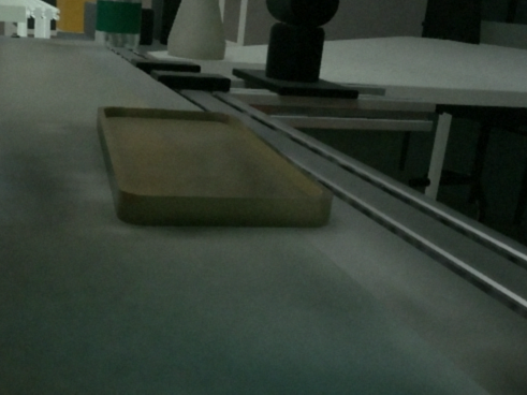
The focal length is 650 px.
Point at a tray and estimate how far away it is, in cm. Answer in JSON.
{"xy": [184, 156], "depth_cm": 28.5}
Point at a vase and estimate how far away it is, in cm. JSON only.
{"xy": [200, 1], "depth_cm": 100.1}
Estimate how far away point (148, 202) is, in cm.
21.0
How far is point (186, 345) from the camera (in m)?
0.144
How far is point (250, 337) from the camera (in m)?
0.149
